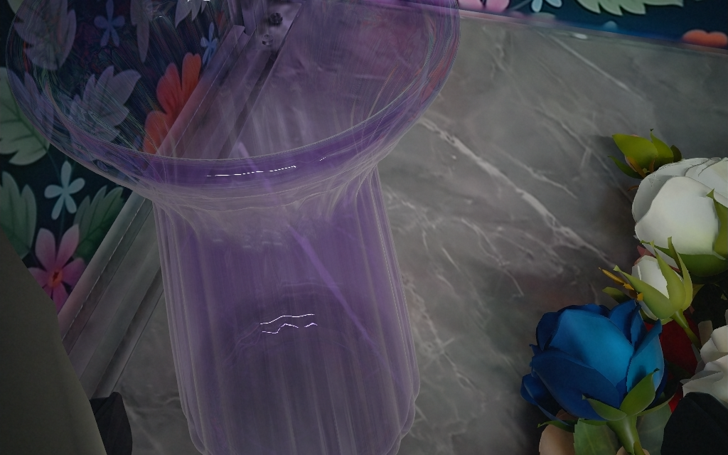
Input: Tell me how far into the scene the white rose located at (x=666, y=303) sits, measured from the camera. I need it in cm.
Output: 25.6 cm
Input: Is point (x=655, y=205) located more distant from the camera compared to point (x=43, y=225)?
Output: No
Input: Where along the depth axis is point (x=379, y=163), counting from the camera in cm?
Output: 41.3 cm
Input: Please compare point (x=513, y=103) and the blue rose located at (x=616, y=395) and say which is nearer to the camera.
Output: The blue rose located at (x=616, y=395)
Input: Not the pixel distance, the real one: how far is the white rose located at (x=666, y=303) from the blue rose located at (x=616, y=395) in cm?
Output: 4.0 cm
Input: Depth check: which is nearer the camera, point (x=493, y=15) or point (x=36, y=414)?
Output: Point (x=36, y=414)
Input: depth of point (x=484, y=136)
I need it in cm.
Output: 42.8 cm
